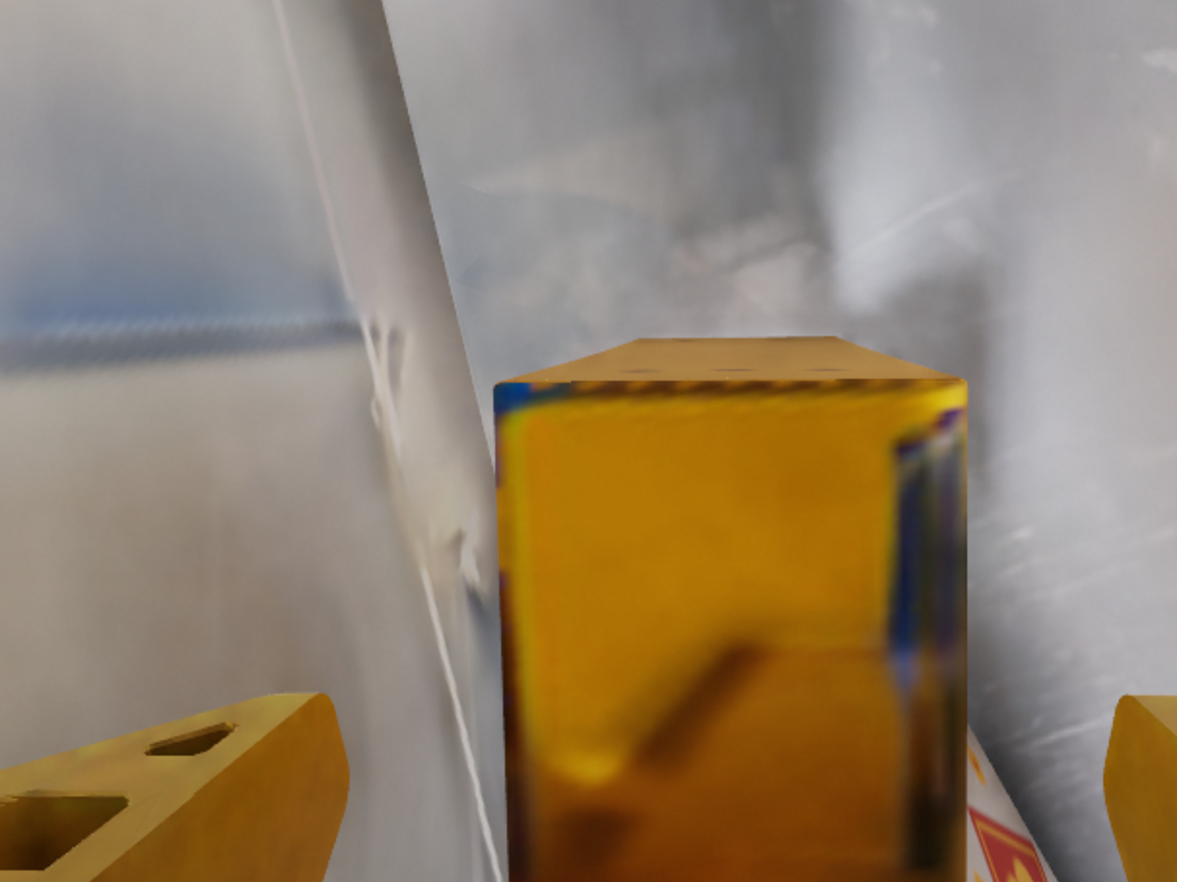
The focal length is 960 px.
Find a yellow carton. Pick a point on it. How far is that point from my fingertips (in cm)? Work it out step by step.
Where the fingertips would meet: at (714, 735), depth ≈ 9.4 cm
Yellow carton: at (754, 587), depth ≈ 11.6 cm
Ahead = object depth - fingertip depth = 11.6 - 9.4 = 2.2 cm
Right of the fingertips ≈ 0.5 cm
Down from the fingertips ≈ -1.0 cm
Total distance = √(ahead² + right² + down²) = √(2.2² + 0.5² + (-1.0)²) = 2.5 cm
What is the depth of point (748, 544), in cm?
11.5
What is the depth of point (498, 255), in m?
0.27
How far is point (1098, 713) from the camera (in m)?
0.28
